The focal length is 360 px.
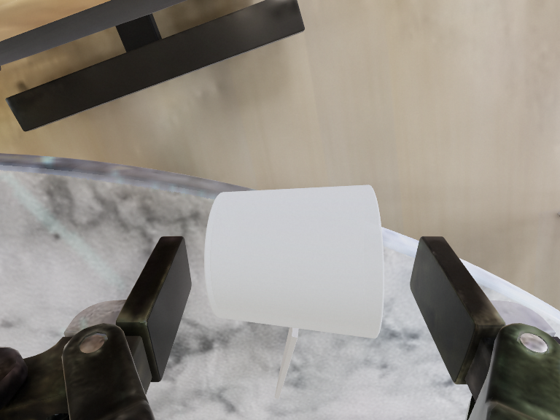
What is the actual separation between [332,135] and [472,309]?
2.608ft

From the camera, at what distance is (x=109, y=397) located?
62 millimetres

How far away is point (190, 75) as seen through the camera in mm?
798

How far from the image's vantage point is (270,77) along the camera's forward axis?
80.1 cm

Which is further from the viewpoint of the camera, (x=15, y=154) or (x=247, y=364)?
(x=247, y=364)

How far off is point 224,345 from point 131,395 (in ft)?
0.347

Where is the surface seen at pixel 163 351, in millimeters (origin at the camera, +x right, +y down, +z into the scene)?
(-30, 37, 93)

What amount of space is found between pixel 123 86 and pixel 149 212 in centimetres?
69.1

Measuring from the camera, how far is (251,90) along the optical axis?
0.811 metres

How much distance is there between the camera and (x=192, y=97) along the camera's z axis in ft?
2.674

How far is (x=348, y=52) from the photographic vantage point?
784 millimetres

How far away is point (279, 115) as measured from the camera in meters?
0.832

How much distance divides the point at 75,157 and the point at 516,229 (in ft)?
3.690

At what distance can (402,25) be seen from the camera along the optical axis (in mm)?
766

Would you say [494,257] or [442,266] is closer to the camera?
[442,266]

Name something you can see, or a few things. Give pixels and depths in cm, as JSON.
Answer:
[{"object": "white cylinder", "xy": [275, 235], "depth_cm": 10.3}]

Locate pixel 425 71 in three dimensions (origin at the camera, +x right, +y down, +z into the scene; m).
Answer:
(0.323, -0.306, 0.800)

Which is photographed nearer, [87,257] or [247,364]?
[87,257]
